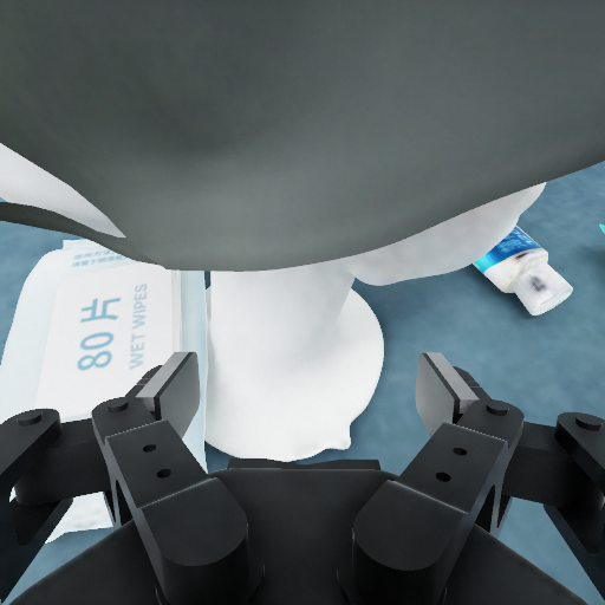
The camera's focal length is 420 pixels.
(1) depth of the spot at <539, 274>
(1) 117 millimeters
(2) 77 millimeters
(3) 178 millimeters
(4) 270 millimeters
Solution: (4)
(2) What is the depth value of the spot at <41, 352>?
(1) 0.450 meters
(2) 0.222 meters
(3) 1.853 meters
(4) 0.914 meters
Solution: (2)
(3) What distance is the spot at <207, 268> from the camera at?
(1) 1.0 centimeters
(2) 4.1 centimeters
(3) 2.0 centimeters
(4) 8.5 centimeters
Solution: (4)
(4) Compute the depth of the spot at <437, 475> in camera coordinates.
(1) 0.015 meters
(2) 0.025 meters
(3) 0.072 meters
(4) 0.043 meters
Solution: (3)
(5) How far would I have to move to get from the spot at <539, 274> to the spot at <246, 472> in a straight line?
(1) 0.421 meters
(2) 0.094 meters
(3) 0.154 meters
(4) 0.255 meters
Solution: (4)
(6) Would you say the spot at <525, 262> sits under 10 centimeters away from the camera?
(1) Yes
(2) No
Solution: (2)
